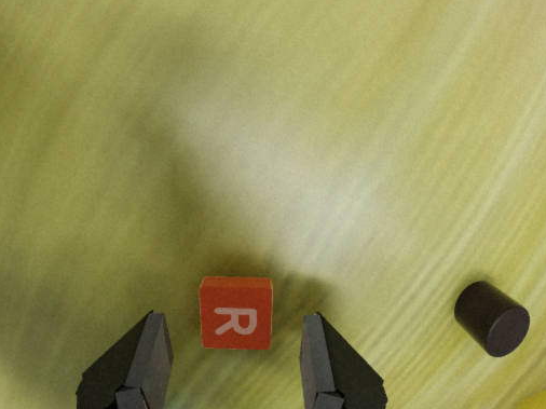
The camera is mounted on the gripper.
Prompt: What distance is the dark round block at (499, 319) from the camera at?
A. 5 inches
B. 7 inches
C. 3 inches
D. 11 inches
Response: A.

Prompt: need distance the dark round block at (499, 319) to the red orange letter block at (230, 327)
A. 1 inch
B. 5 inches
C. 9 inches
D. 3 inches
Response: B.

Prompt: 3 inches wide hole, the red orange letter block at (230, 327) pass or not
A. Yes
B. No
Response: A.

